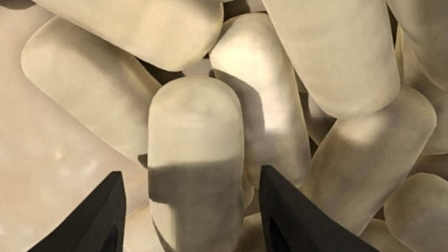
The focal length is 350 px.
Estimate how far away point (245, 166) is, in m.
0.123
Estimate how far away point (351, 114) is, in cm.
9.7
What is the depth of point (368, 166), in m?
0.105
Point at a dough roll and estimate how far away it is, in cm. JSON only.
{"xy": [182, 220], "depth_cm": 10.1}
